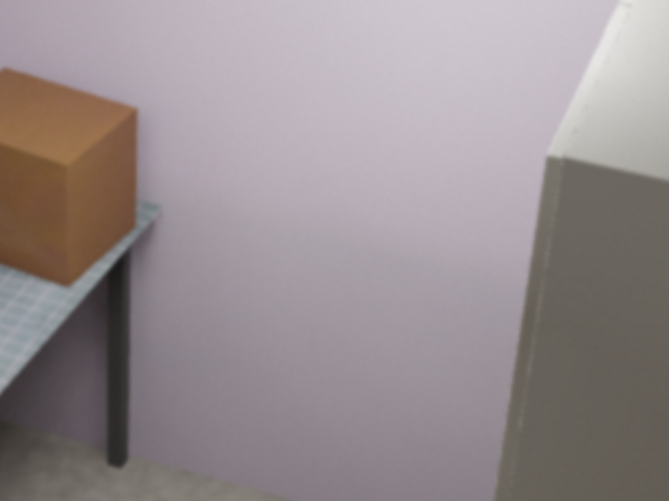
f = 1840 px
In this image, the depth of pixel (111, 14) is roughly 3.90 m.
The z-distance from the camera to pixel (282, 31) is 3.79 m.
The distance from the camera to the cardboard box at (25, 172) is 3.73 m.
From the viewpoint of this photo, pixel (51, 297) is 3.80 m away.
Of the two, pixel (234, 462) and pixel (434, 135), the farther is pixel (234, 462).
